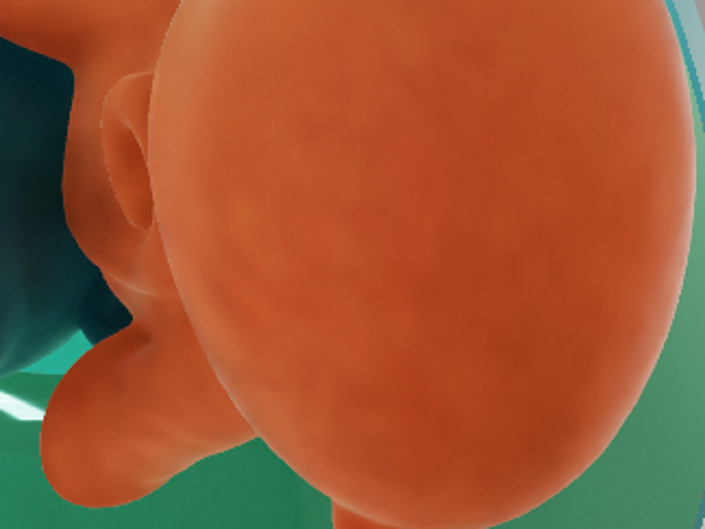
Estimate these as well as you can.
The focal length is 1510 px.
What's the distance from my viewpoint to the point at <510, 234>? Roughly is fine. About 9 centimeters.
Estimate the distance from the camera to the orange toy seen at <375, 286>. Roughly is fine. About 9 centimeters.
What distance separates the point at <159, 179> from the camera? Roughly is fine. About 11 centimeters.
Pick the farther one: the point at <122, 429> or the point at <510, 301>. The point at <122, 429>.
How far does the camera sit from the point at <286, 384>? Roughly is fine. About 10 centimeters.
